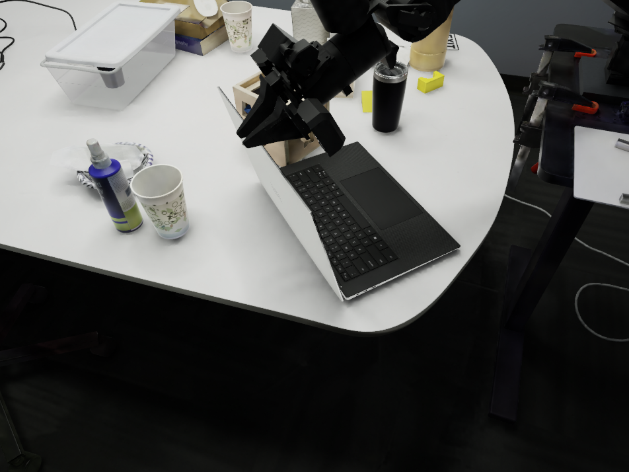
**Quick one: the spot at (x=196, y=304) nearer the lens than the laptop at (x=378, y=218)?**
No

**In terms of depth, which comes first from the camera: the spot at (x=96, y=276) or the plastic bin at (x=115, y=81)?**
plastic bin at (x=115, y=81)

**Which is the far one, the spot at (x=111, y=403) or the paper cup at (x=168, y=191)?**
spot at (x=111, y=403)

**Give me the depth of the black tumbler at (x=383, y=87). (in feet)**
3

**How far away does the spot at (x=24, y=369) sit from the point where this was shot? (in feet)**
5

